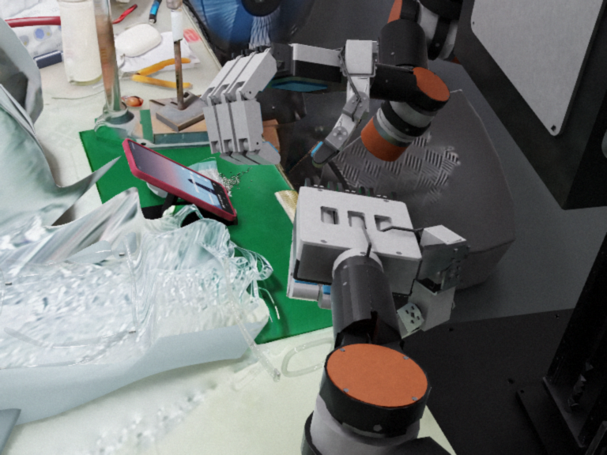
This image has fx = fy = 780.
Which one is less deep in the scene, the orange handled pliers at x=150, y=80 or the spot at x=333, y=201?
the spot at x=333, y=201
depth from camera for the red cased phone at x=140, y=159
around 100.5cm
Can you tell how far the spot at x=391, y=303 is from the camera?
around 55.7cm
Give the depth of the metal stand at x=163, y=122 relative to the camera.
around 122.1cm
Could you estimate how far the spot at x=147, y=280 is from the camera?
around 93.2cm
